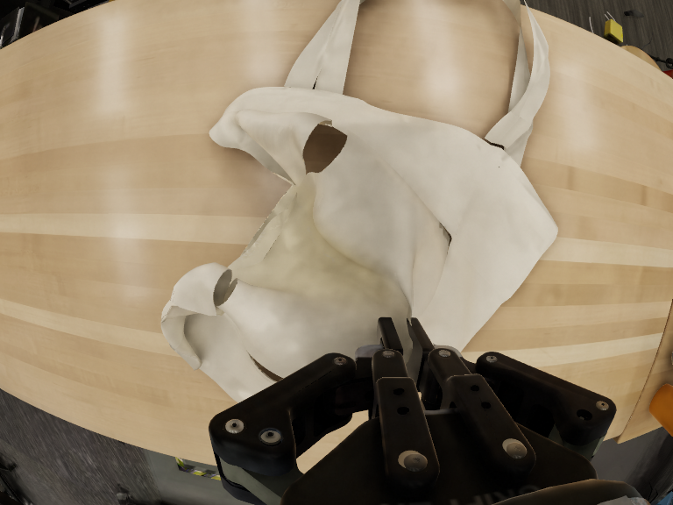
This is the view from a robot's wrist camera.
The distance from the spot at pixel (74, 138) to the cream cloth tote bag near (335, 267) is 0.34m.
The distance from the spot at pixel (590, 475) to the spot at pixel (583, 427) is 0.02m.
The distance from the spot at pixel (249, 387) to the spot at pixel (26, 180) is 0.39m.
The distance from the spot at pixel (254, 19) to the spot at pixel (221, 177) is 0.16m.
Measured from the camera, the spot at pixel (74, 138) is 0.28m away.
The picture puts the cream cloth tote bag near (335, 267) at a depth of 0.21m.
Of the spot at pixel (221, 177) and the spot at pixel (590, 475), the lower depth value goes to the spot at pixel (590, 475).
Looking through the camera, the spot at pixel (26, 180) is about 0.29m away.
